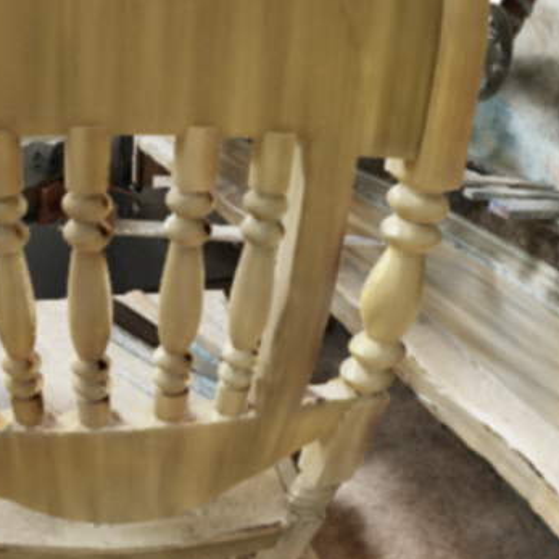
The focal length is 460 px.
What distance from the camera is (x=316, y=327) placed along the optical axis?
288mm

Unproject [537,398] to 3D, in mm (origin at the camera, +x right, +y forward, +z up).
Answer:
(296, 454, -135)

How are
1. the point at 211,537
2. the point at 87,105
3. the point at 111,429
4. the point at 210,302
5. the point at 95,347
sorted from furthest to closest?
the point at 210,302 → the point at 211,537 → the point at 111,429 → the point at 95,347 → the point at 87,105

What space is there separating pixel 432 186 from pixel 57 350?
1.598 feet

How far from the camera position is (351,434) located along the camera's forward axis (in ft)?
1.179

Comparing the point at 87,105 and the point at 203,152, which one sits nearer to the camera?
the point at 87,105

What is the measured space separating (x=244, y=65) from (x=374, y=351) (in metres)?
0.217

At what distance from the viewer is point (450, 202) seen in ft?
1.920

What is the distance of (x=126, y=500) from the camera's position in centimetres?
30.3

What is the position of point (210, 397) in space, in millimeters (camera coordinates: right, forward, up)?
(-78, 528, -140)

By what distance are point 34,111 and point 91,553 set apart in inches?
14.72

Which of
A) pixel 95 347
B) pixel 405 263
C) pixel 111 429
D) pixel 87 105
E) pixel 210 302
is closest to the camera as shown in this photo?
pixel 87 105

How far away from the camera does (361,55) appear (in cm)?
21.6

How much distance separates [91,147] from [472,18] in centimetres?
22.8

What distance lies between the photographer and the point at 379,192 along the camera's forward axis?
657 mm

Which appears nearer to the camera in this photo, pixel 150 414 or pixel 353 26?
pixel 353 26

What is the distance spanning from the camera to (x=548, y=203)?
46.4 centimetres

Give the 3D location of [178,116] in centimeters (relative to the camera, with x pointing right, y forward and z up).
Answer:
(-4.4, 19.2, 7.3)

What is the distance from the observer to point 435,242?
0.948 feet

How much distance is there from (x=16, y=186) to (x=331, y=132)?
0.158 metres

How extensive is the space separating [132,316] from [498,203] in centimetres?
45.7

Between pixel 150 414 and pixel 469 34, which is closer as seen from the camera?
pixel 469 34

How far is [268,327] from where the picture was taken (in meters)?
0.290
